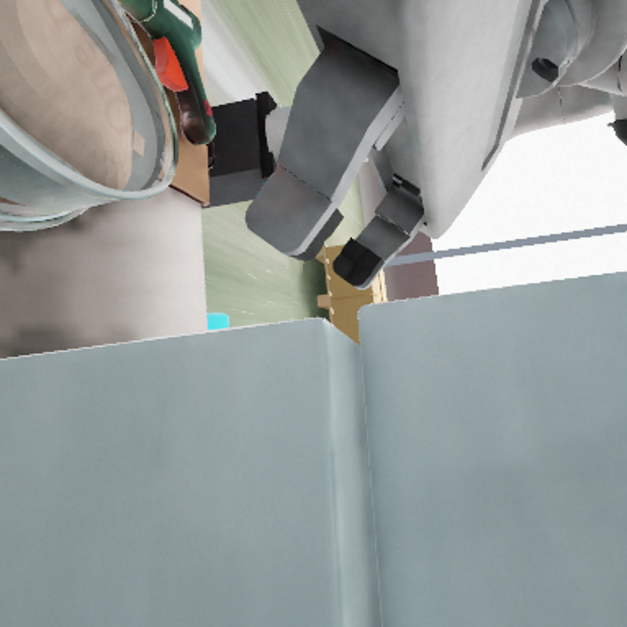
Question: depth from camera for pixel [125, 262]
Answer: 407 millimeters

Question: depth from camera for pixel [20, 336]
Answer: 312 millimeters

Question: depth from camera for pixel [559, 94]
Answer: 538 millimeters

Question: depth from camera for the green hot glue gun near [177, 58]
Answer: 454 millimeters

